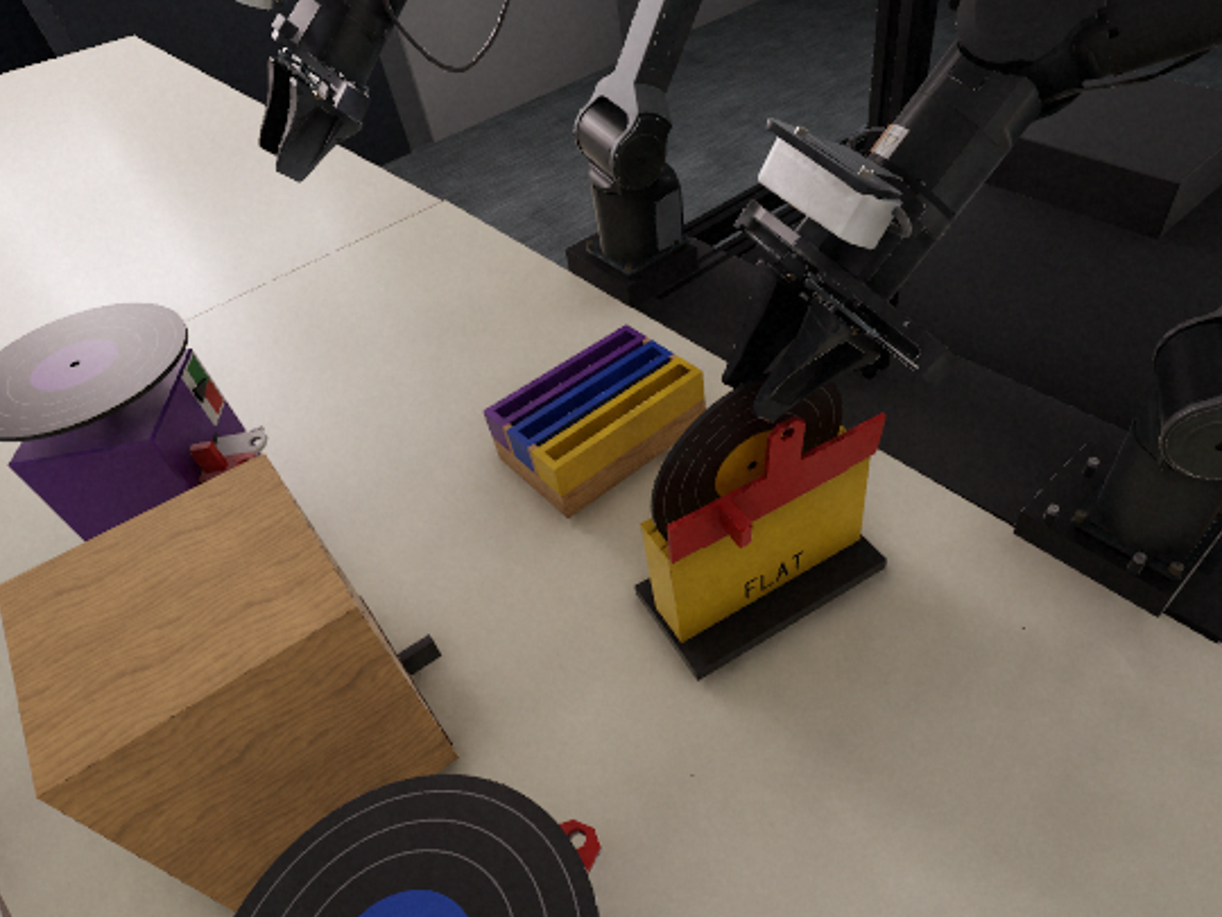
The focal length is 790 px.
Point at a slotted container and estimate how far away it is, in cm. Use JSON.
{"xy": [582, 422], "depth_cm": 68.2}
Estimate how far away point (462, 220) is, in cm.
107.3
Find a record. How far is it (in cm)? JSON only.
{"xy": [93, 370], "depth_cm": 55.6}
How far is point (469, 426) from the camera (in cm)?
78.5
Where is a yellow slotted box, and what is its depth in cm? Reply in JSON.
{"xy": [729, 542], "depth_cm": 53.5}
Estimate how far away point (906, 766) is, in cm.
51.9
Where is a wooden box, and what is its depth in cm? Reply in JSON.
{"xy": [143, 637], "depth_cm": 41.2}
